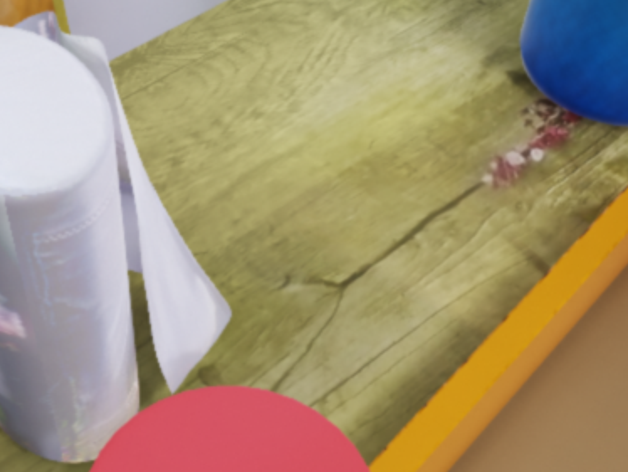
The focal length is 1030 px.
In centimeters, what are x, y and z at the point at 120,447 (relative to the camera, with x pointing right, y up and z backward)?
(-3.6, -3.9, -18.5)

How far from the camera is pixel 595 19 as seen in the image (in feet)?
1.685

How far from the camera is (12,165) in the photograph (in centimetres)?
28.9

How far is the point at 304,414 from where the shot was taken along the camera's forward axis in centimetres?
19.4

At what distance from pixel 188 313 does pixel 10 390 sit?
7.3 centimetres

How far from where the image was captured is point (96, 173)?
29.5 centimetres

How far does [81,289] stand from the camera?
32.0 centimetres

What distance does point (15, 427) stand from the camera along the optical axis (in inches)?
15.18

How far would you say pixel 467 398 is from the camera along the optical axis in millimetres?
372

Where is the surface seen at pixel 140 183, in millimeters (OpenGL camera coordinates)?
(-62, 18, -363)

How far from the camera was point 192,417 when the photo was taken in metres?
0.191

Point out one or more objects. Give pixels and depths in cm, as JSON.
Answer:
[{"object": "white roll", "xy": [52, 183], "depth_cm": 28.6}]
